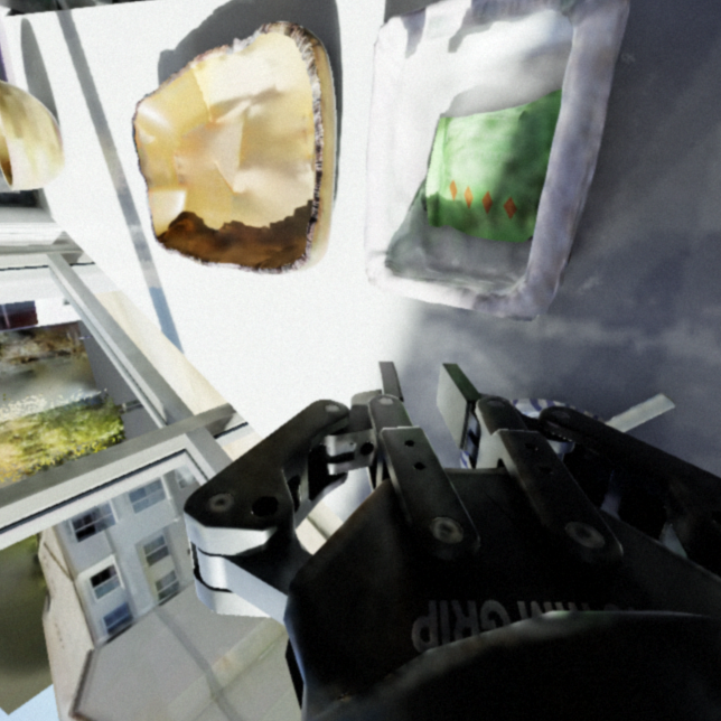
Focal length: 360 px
For this image, determine the depth of the point at (166,243).
A. 62.1 cm
B. 135.1 cm
=> A
Depth-wise, the wooden tray @ (224,172) or the basket @ (528,10): which comes first?
A. the wooden tray
B. the basket
=> B
Which would the camera see as farther away: the light wooden bowl @ (38,143) or the point at (389,259)?
A. the light wooden bowl @ (38,143)
B. the point at (389,259)
=> A
Farther one, the point at (539,550) or the point at (161,18)?
A. the point at (161,18)
B. the point at (539,550)
=> A
